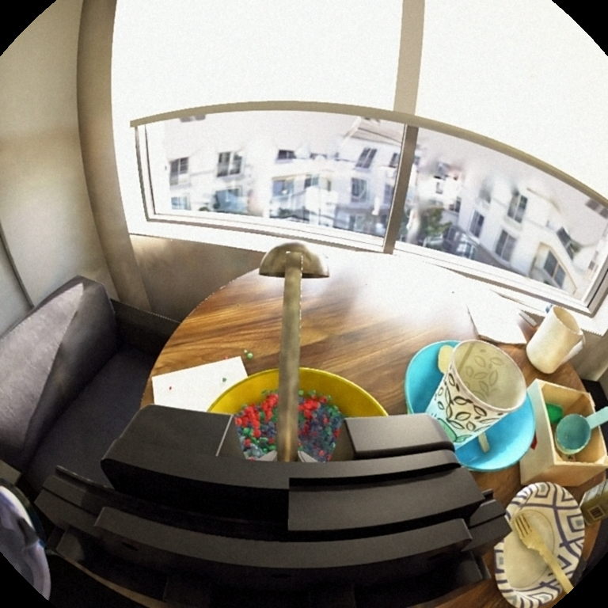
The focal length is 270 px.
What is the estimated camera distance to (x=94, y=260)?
128.1cm

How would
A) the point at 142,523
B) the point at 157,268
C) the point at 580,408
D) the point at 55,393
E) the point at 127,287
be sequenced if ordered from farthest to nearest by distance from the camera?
the point at 127,287
the point at 157,268
the point at 55,393
the point at 580,408
the point at 142,523

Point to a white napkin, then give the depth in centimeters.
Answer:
[495,319], 45.8 centimeters

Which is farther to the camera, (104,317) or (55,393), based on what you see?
(104,317)

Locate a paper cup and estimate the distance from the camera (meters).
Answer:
(484, 370), 0.244 meters

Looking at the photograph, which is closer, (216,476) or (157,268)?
(216,476)

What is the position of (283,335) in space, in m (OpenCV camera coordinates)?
(-0.013, 0.020, 0.173)

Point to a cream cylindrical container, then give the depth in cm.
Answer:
[542,352], 33.8 cm

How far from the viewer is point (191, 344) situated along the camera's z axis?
363 millimetres

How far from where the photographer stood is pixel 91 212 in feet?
3.815

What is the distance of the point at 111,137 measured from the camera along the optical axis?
86.8 cm

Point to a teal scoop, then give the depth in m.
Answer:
(566,434), 0.230 m

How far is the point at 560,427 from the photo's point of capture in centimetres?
23.7

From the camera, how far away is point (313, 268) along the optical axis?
21.1 cm

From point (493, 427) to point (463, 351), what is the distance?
137mm

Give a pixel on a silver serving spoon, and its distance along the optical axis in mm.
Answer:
(299, 257), 208 mm

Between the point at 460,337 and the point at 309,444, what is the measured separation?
33.2 cm

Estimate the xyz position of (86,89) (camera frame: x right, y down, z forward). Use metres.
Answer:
(-1.081, -1.065, 0.717)

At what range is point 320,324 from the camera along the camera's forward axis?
0.419m

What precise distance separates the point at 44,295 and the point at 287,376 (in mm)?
1587

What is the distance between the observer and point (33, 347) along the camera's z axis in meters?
0.659

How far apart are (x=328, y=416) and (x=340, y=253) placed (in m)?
0.437
